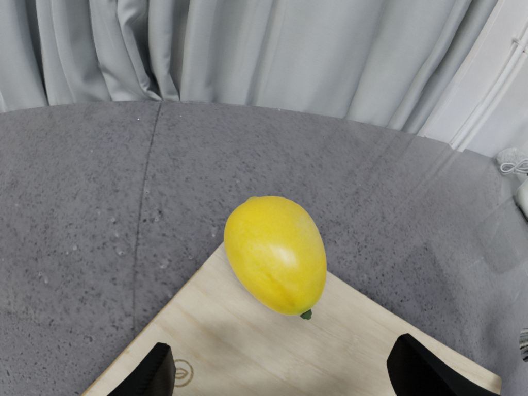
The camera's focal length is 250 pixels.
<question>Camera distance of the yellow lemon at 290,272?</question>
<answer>It's roughly 136 millimeters from the lens.</answer>
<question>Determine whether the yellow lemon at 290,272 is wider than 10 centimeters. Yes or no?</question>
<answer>no</answer>
